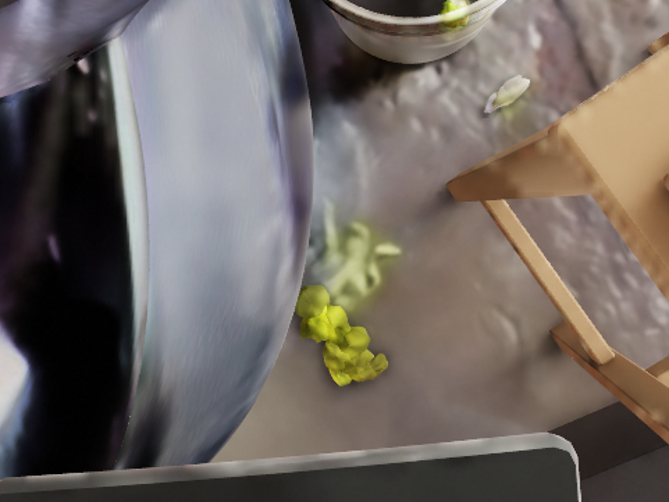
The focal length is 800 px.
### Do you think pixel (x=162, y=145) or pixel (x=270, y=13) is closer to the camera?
Closer: pixel (x=162, y=145)

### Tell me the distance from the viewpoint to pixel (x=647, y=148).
Depth: 33 cm.

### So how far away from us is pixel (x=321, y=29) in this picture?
That's 121 cm.

